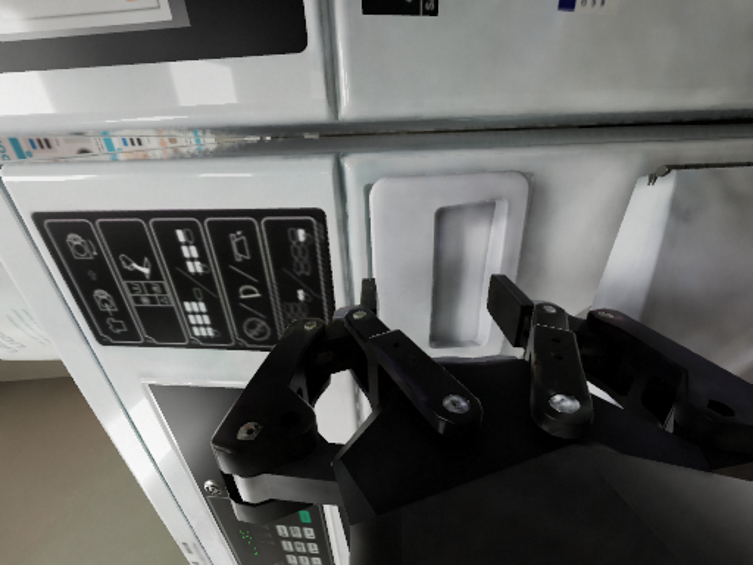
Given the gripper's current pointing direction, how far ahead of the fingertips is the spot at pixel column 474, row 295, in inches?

About 1.5 inches.

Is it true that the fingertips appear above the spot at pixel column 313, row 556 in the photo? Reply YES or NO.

YES.

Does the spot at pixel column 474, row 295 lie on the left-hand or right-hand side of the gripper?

Right.

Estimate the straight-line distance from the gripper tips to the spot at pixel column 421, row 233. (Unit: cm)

About 3.5 centimeters.

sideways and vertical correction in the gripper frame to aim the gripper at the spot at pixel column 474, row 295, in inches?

Right by 1.5 inches; down by 0.9 inches.

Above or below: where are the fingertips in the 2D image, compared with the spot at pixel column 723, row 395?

Above.

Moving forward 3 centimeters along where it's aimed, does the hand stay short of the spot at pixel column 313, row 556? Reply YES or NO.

YES.

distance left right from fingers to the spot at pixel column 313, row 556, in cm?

Left by 10.6 centimeters.

